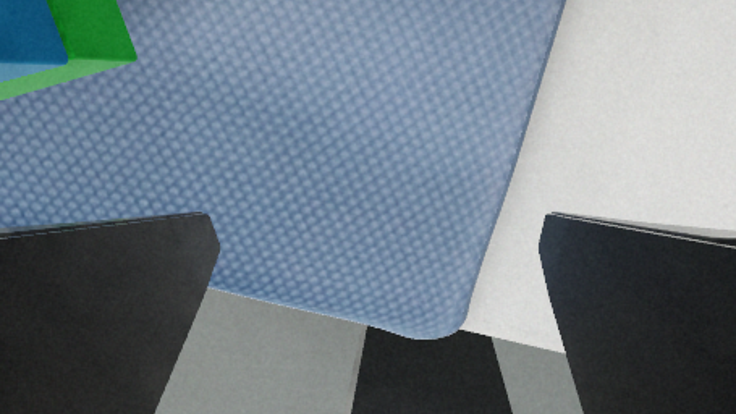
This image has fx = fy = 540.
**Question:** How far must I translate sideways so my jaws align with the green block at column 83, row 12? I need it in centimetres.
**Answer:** Left 10.1 cm.

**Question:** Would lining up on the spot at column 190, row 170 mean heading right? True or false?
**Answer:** False.

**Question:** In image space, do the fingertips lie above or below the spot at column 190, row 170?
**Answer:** Below.

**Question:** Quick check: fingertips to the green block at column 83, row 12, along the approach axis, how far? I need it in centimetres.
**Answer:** 8.7 cm.

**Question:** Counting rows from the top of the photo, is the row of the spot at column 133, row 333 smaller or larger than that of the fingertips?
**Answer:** Larger.

